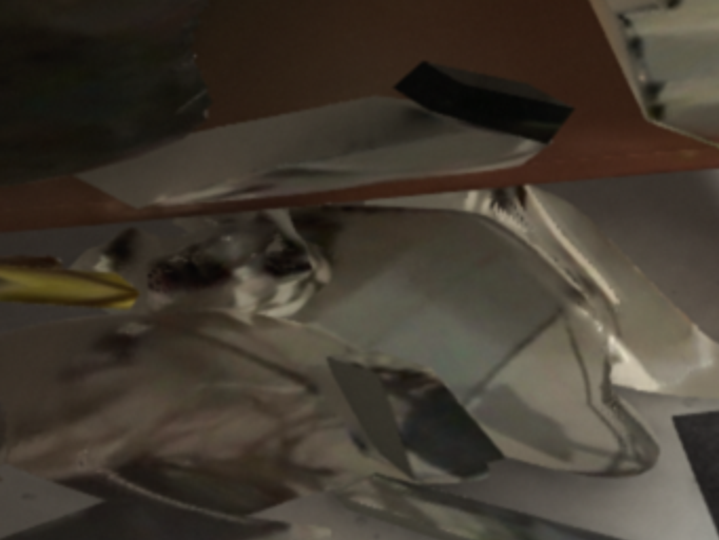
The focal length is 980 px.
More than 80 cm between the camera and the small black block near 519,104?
No

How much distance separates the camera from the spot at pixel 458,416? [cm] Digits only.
65.6

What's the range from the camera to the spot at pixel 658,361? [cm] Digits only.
73.8

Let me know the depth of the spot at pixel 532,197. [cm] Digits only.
76.6

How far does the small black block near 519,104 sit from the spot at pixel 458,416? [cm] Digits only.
22.4

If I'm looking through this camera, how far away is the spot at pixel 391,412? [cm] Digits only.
66.4

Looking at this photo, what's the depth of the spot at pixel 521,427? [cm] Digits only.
69.7

